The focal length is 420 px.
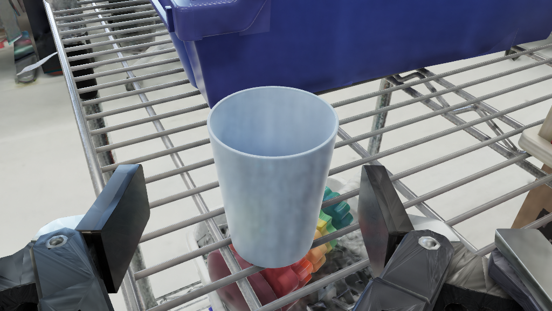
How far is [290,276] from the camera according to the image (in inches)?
24.44

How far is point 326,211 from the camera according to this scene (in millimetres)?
736

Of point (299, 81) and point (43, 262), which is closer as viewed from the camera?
point (43, 262)

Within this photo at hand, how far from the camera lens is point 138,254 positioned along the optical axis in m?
0.699

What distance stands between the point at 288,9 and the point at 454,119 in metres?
0.167

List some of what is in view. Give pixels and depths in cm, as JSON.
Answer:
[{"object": "light blue cup", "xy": [280, 215], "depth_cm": 15.6}]

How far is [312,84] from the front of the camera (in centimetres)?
29.5

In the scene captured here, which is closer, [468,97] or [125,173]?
[125,173]

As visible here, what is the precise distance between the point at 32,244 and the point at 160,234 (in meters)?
0.094

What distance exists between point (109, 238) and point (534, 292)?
0.100 meters

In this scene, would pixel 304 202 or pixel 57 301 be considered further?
pixel 304 202

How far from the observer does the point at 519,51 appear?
1.272 feet

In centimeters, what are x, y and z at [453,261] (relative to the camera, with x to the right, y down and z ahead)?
(4.3, 2.6, 10.1)

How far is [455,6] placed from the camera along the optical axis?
30.4cm

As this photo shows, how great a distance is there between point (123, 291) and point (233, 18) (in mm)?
146

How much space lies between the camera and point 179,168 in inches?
9.28

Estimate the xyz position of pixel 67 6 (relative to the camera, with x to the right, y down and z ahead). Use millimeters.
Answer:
(-222, -158, 442)

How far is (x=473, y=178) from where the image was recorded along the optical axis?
0.233 m
